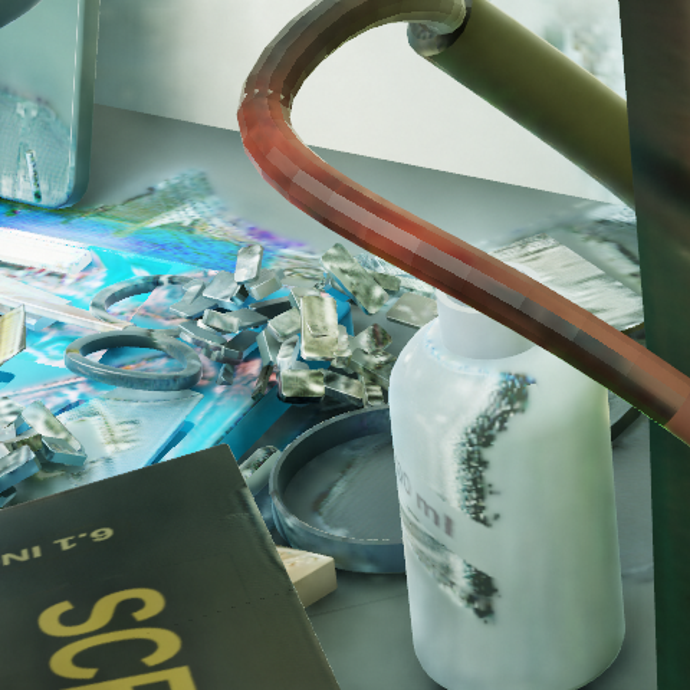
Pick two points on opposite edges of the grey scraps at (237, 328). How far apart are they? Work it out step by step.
True span: about 1.5 cm
Edge pixels: (204, 355), (258, 313)
Apparent span = sqrt((258 - 204)^2 + (355 - 313)^2) = 68 px
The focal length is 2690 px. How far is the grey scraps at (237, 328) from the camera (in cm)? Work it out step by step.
Depth = focal length * true span / apparent span = 2690 * 1.5 / 68 = 59.3 cm
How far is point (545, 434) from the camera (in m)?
0.451
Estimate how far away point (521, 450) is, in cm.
45.1
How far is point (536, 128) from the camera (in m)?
0.319
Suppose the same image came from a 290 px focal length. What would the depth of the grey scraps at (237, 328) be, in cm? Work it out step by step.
Depth = focal length * true span / apparent span = 290 * 1.5 / 68 = 6.4 cm
